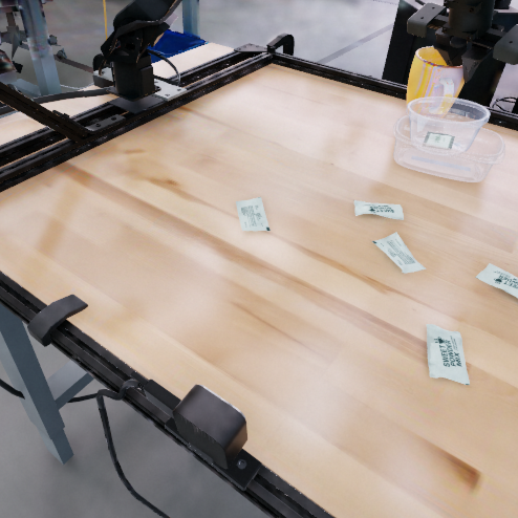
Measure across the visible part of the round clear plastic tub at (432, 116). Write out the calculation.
Real size: about 9.5 cm
Edges: (407, 113), (480, 128)
Size in the image = sqrt((480 - 407)^2 + (128 - 113)^2) = 75 px
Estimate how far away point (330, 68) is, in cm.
92.7
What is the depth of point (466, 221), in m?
0.578
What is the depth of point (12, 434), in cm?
120.5
